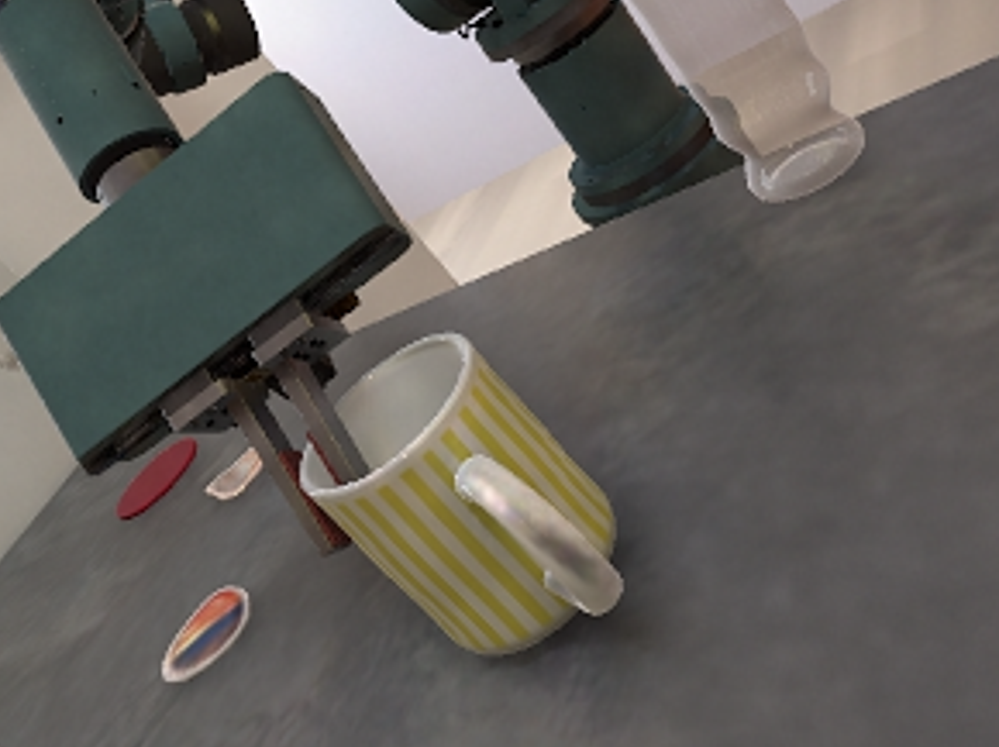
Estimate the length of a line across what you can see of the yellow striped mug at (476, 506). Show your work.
Physical span ≈ 12.0 cm
Edge pixels: (354, 385), (578, 608)
Span in pixels = sqrt((578 - 354)^2 + (608 - 385)^2) = 316 px
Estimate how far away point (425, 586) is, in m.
0.33
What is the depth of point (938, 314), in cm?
34.6
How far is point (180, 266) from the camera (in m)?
0.35
